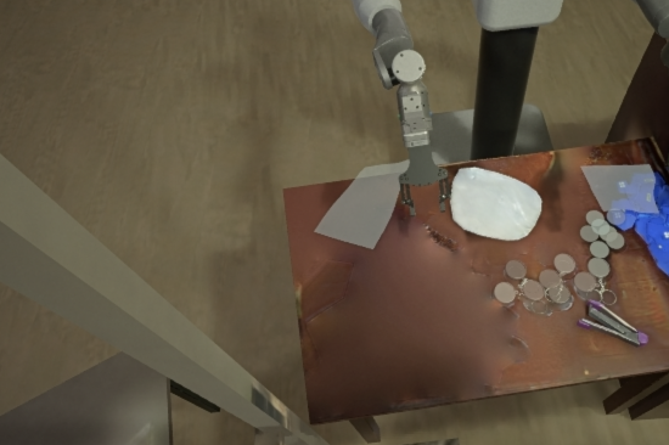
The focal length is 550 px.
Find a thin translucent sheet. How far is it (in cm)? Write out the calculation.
Position in the image: (629, 190)
Endpoints: (592, 189), (654, 188)
Size in the image = sqrt((654 - 592)^2 + (189 - 188)^2) = 62 px
Physical size: about 12.7 cm
Distance = focal length * physical size / size in the image = 550 * 12.7 / 62 = 112.7 cm
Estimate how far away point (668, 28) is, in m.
1.068
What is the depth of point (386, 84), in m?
0.980
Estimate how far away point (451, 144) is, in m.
1.870
